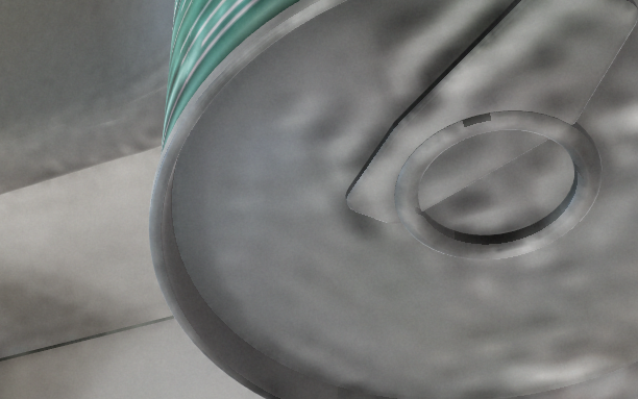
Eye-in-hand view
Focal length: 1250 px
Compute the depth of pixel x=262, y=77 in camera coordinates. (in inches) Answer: 4.4 in.
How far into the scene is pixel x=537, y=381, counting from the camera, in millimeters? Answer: 146 mm.
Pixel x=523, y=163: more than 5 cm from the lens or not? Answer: Yep.
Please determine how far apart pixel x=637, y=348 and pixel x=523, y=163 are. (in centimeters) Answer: 3.3 cm.
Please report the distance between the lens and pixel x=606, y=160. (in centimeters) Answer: 12.2 cm.
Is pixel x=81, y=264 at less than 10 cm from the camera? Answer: Nope.
